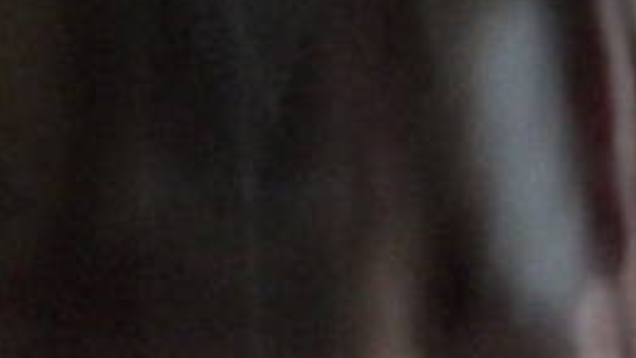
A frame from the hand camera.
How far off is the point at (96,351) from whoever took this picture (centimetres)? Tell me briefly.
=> From where the picture was taken, the point at (96,351) is about 2.2 cm away.
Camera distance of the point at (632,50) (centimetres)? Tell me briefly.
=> Along the camera's viewing axis, the point at (632,50) is 2.7 cm out.
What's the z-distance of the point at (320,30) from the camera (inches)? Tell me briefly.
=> The estimated depth of the point at (320,30) from the camera is 0.8 in.
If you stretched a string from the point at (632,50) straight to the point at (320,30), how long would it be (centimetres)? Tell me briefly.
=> The point at (632,50) and the point at (320,30) sit about 1.3 cm from each other.
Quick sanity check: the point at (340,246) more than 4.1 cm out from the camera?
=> no
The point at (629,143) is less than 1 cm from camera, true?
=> no
